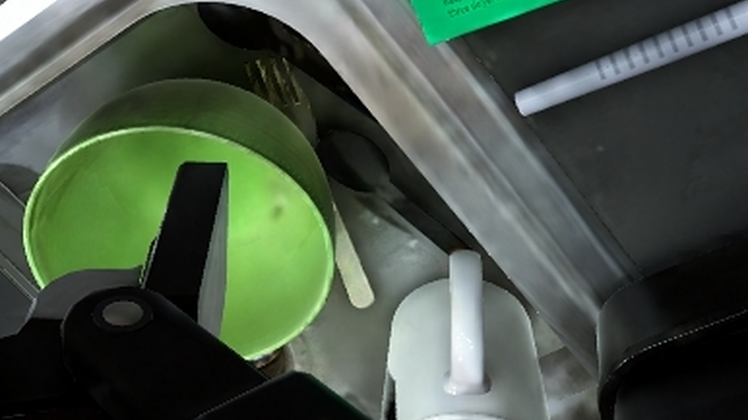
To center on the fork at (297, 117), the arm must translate left.
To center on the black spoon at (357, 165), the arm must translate left.
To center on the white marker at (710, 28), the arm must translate right.
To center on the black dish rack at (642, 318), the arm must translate right.
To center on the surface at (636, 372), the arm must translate right.
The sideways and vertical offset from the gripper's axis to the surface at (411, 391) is 2 cm to the right and 25 cm down.
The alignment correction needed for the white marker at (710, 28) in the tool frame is 10 cm to the right and 3 cm down.
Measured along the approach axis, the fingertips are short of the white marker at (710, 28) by 19 cm.
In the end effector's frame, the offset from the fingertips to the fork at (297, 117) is 4 cm to the left, 13 cm down and 35 cm forward.
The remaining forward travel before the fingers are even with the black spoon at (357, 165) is 36 cm.
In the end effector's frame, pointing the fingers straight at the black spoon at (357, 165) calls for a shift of 1 cm to the left and 16 cm down.
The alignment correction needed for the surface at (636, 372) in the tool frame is 8 cm to the right and 15 cm down.
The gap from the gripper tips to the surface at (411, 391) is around 39 cm.
